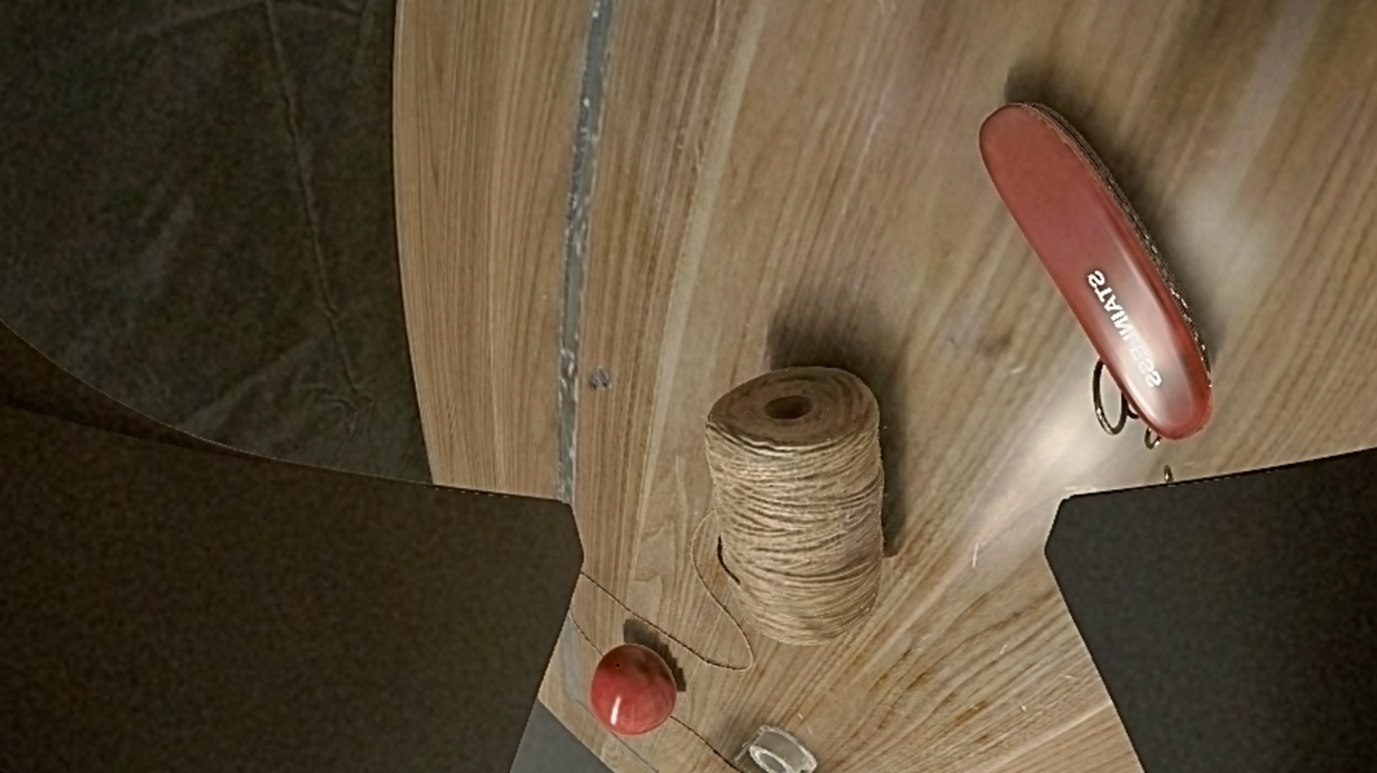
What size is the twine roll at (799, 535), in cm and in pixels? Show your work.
True span ≈ 11.8 cm
Opposite edges: (787, 368), (808, 644)
Apparent span = √((808 - 787)² + (644 - 368)²) = 277 px
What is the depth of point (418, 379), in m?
0.582
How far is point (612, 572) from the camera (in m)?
0.474
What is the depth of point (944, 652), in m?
0.291
